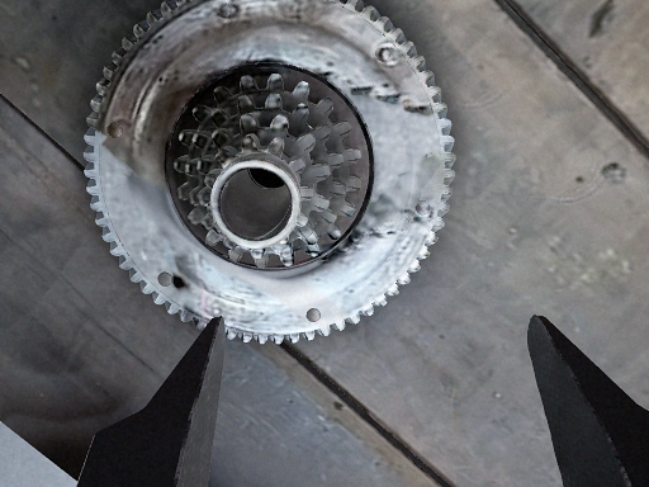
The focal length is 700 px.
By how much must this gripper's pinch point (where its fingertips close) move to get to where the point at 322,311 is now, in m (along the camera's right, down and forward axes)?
(-0.010, 0.009, 0.110)

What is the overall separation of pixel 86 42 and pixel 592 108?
0.564 feet

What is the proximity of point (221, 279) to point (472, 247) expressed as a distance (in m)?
0.089

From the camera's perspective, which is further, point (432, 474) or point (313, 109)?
point (432, 474)

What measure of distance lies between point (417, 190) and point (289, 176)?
0.082 metres

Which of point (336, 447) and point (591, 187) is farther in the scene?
point (336, 447)

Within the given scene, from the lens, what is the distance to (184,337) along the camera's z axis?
0.838ft

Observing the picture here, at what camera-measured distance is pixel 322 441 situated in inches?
10.44

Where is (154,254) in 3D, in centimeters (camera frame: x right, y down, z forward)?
(-5.7, 0.4, 23.3)

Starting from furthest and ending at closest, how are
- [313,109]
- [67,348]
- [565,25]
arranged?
[67,348]
[565,25]
[313,109]

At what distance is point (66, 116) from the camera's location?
9.38 inches

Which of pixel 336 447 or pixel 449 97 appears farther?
pixel 336 447

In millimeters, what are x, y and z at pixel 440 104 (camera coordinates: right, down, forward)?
(37, -45, 225)

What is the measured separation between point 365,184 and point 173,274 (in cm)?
7.1

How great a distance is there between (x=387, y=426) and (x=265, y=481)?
0.168 ft

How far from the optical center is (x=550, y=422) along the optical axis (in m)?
0.115

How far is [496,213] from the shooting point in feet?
0.811

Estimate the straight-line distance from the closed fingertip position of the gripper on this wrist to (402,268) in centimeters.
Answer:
10.8

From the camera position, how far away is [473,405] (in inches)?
10.40

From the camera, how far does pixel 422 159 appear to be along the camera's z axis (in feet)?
0.747

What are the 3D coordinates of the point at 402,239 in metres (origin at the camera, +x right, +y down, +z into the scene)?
(0.026, -0.001, 0.234)

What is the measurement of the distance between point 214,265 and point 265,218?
5.3 cm

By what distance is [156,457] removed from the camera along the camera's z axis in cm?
9.0

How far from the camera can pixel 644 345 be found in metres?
0.259

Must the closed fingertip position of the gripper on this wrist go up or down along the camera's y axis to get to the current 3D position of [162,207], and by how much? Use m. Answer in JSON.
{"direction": "up", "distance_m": 0.026}

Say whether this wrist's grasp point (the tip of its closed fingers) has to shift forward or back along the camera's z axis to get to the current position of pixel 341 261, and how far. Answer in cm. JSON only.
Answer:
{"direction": "forward", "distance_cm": 10.5}

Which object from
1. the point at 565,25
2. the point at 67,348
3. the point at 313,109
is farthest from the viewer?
the point at 67,348
